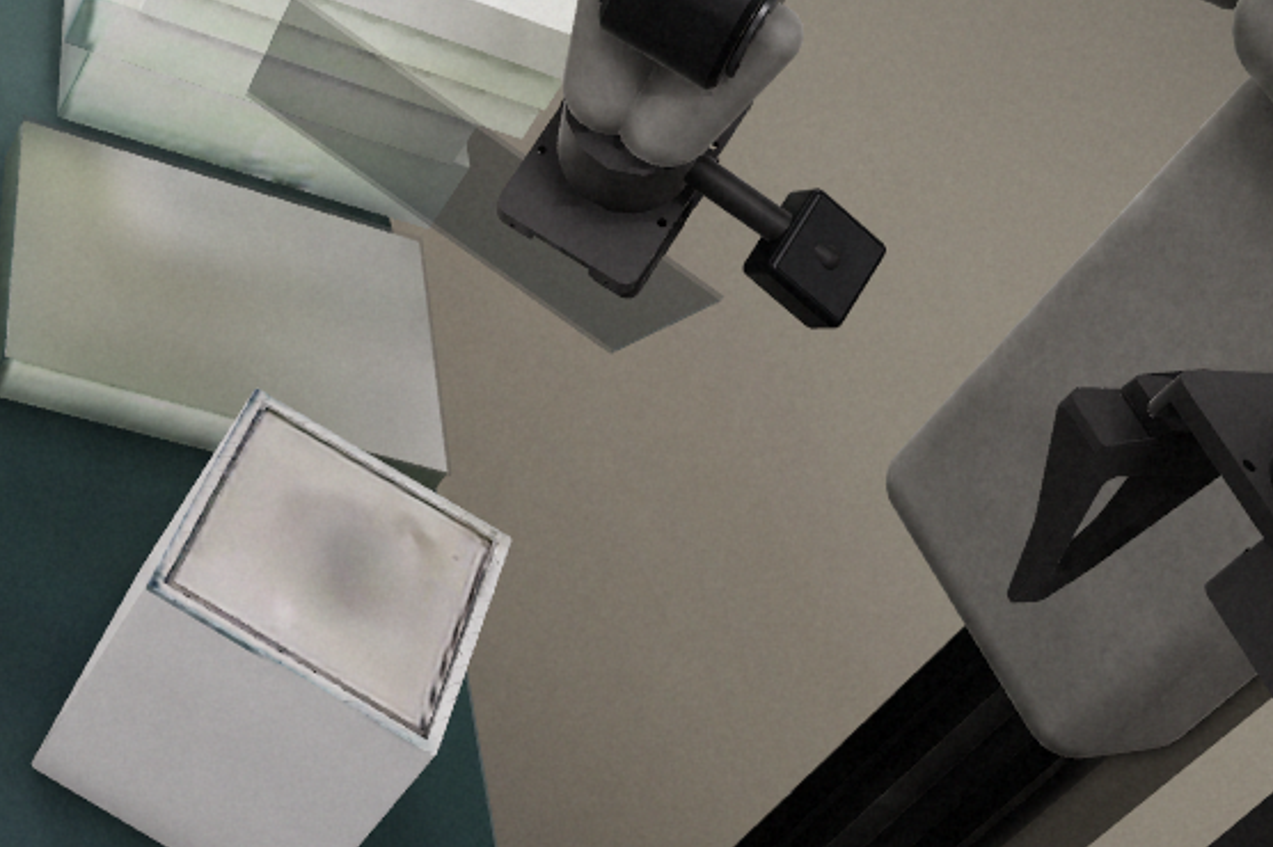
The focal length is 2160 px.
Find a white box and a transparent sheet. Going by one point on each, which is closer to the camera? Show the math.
White box: pixel (250, 646), depth ≈ 81.5 cm
Transparent sheet: pixel (406, 136), depth ≈ 102.4 cm
Comparison: 81.5 < 102.4
Closer: white box
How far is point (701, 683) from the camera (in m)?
2.24
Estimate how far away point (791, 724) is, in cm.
225.8
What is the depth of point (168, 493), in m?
1.03
